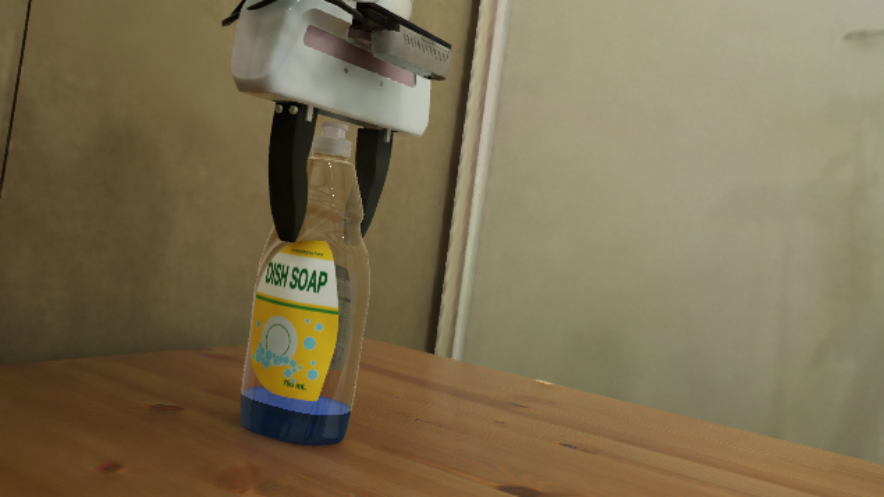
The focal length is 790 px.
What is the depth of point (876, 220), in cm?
104.4
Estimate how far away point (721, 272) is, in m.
1.138
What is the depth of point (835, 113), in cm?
108.1
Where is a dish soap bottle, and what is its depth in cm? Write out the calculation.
Location: (291, 401)
Endpoints: (290, 442), (331, 154)
Apparent span = √((331 - 290)² + (442 - 154)²) = 291 px
Real span ≈ 21.8 cm
Depth = focal length · real span / apparent span = 790 · 21.8 / 291 = 59.2 cm
